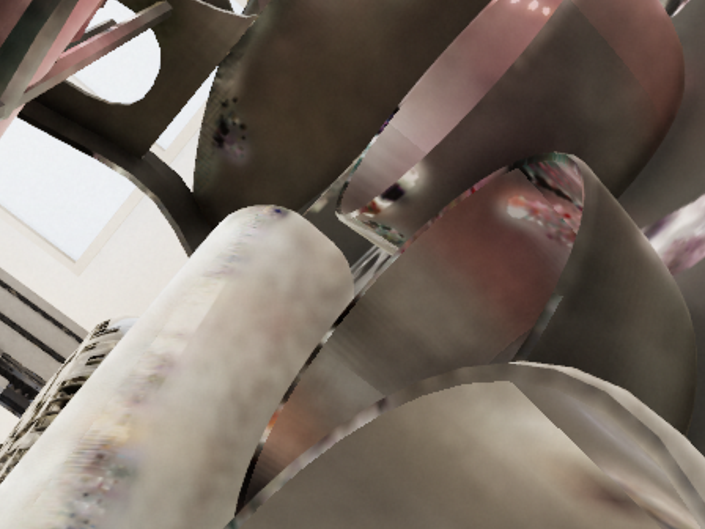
(1) Find the real distance, not the image one, between the surface at (x=672, y=249) and the surface at (x=293, y=54). Use centimeters.
Solution: 23.8
(2) From this vantage point, how far off is the surface at (x=169, y=328)? Use centimeters.
Solution: 23.5
(3) Where along the depth axis is the surface at (x=672, y=249), counting from the camera? Use centimeters.
Solution: 16.0
(4) is the surface at (x=460, y=496) nearer to camera compared to the surface at (x=293, y=54)
Solution: Yes.
(5) Measure the straight-line distance from the surface at (x=268, y=277) to the surface at (x=460, y=496). Use centimeters.
Solution: 18.9
